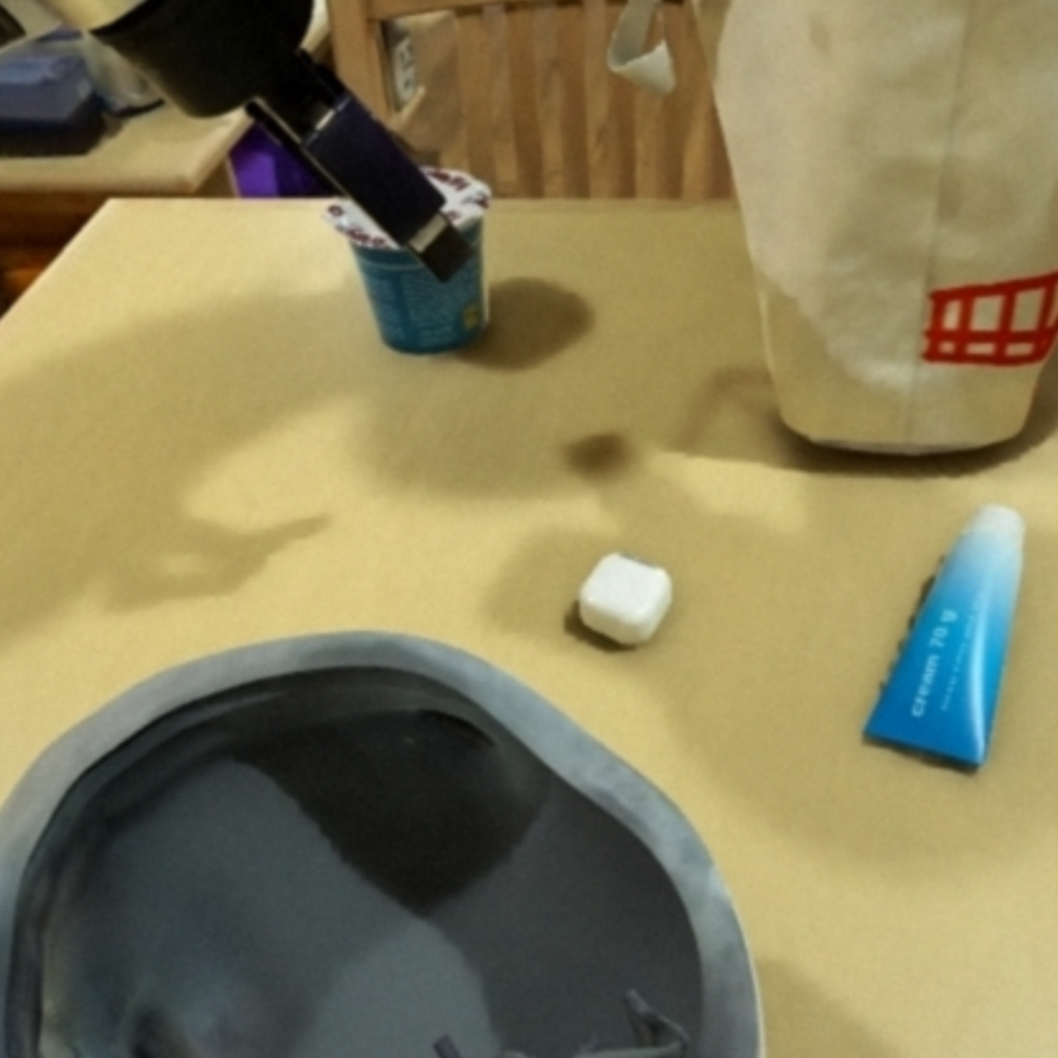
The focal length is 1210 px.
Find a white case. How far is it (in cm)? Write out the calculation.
Pixel: (619, 606)
Opposite edges: (587, 581), (663, 615)
Apparent span = sqrt((663 - 587)^2 + (615 - 581)^2) = 83 px
Real span ≈ 3.9 cm
Distance from the camera = focal length * real span / apparent span = 1210 * 3.9 / 83 = 56.9 cm
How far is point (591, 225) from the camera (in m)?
0.86
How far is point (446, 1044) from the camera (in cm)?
28.7
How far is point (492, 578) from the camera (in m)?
0.61
